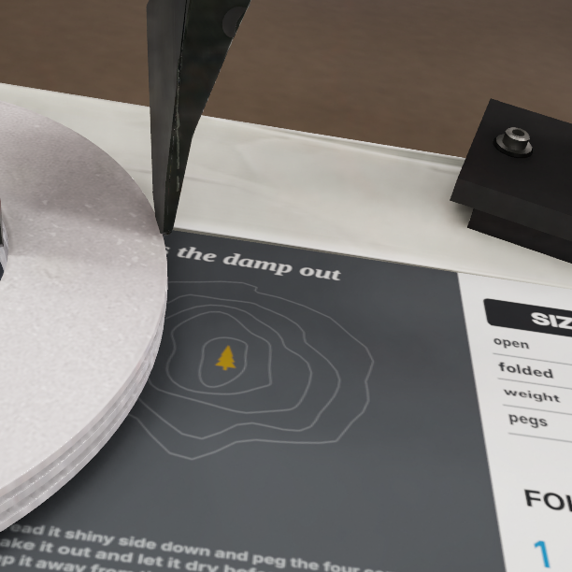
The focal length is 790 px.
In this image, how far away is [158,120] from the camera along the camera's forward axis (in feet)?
0.823

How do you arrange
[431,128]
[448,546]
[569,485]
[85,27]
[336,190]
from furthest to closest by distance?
[85,27], [431,128], [336,190], [569,485], [448,546]

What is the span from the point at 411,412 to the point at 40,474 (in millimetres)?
110

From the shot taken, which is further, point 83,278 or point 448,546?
point 83,278

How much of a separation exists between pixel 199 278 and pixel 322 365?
2.13 inches

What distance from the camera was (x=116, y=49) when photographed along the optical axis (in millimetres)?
1915

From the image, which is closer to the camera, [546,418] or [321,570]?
[321,570]

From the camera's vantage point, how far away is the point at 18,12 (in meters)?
1.982

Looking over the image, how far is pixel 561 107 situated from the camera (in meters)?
2.028

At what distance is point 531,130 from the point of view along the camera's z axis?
1.111 ft

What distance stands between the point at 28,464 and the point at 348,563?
83 mm

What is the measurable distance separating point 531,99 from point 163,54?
196.3cm

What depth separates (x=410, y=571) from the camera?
0.662 feet

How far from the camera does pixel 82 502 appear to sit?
203 mm

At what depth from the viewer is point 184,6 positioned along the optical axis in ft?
0.685

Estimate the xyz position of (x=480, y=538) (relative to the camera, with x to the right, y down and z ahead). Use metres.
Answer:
(0.052, 0.068, 0.212)

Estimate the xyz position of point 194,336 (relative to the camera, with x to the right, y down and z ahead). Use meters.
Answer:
(-0.029, 0.016, 0.251)

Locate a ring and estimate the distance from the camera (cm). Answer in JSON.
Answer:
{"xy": [85, 456], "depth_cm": 20.3}
